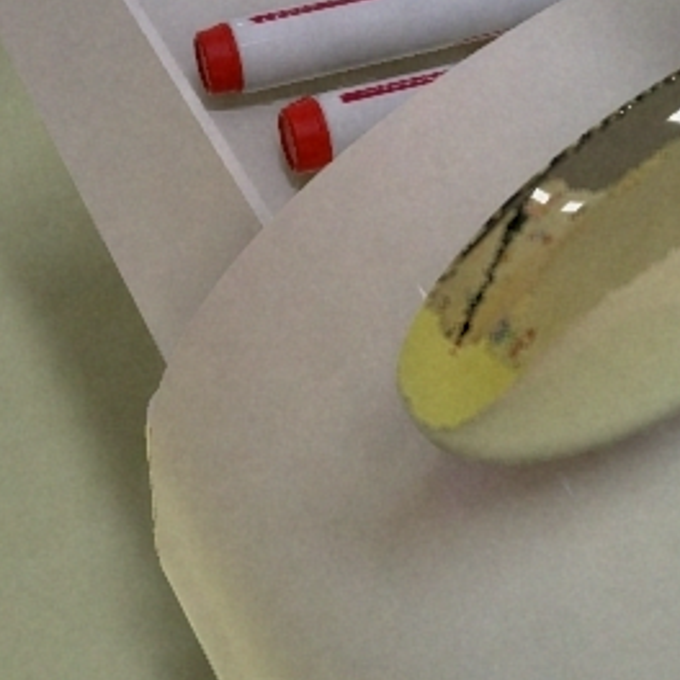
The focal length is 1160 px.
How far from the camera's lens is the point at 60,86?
23.2 cm

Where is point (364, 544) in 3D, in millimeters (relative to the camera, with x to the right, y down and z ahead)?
(3, 27, 159)

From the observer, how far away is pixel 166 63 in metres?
0.20

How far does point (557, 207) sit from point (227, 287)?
0.09 metres

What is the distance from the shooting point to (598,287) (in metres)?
0.10

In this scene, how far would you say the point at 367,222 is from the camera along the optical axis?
162 mm

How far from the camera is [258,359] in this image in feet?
0.57

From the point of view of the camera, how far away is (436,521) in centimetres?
15.1

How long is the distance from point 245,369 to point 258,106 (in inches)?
3.36

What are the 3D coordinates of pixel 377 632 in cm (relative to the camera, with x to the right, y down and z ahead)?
(0.5, 3.9, 15.8)

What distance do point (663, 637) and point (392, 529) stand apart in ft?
0.12

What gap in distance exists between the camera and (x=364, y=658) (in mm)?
161

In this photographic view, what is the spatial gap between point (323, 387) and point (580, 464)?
0.130 feet

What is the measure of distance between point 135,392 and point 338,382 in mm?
235

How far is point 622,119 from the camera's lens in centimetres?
9.6

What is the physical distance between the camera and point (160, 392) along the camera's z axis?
0.644 feet

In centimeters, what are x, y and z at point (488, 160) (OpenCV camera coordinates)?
(2.0, -2.4, 15.6)
